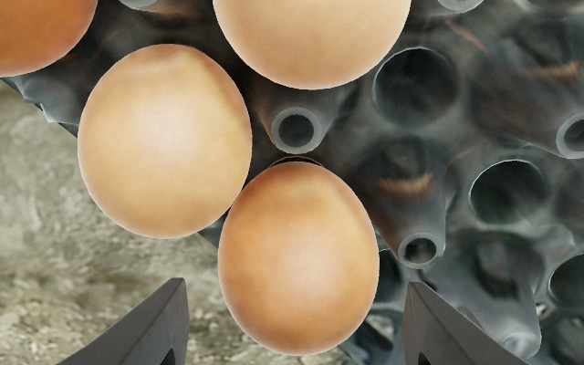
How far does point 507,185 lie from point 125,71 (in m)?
0.126

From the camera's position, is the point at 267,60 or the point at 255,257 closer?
the point at 267,60

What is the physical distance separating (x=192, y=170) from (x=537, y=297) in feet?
0.421

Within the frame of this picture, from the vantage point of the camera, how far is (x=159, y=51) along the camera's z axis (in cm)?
11.3

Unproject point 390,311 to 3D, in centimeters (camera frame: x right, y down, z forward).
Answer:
(3.3, 4.3, 17.6)

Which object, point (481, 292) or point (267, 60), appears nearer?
point (267, 60)

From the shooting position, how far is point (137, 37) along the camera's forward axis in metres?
0.134

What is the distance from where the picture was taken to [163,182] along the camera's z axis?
0.320 ft

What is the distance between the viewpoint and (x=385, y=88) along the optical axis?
0.539ft

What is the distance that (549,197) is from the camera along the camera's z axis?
155mm

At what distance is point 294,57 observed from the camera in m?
0.087

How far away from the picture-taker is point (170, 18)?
127 millimetres

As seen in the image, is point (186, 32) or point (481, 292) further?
point (481, 292)

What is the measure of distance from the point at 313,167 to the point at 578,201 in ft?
0.256

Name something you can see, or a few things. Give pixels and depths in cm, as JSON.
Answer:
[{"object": "egg", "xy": [307, 284], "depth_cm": 11.0}]

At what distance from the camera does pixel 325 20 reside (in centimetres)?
8.2

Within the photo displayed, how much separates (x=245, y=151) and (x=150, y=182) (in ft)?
0.073

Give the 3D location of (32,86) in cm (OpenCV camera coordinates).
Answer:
(-6.3, -2.3, 12.8)
